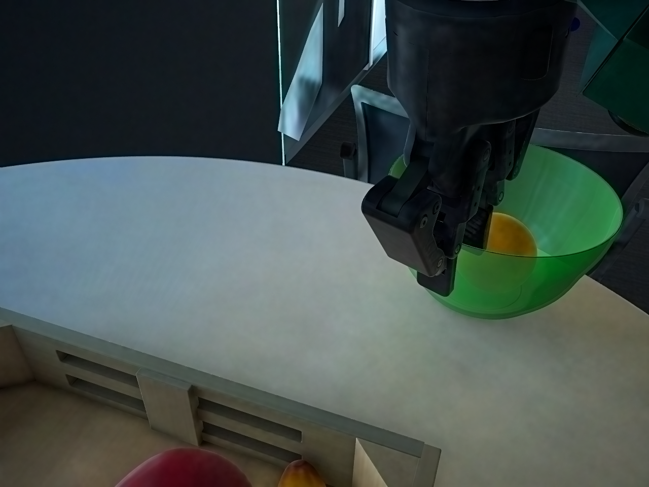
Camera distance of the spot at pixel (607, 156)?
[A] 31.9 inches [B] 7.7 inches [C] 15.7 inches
[A] 31.9 inches

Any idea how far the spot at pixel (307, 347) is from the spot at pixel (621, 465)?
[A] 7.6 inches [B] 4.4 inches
[A] 7.6 inches

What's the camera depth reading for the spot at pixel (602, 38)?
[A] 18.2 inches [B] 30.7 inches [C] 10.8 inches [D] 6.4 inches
[D] 6.4 inches

